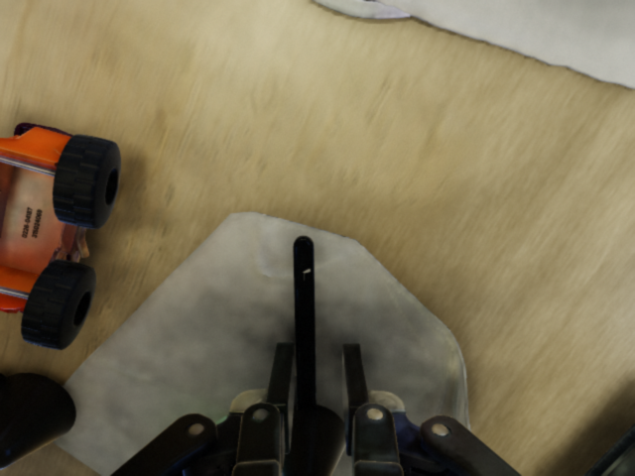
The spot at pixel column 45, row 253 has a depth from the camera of 6.0 inches.
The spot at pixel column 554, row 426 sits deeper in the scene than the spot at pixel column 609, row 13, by 2.3 inches.
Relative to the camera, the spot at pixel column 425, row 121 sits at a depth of 6.2 inches.
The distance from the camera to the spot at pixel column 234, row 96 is 6.1 inches.
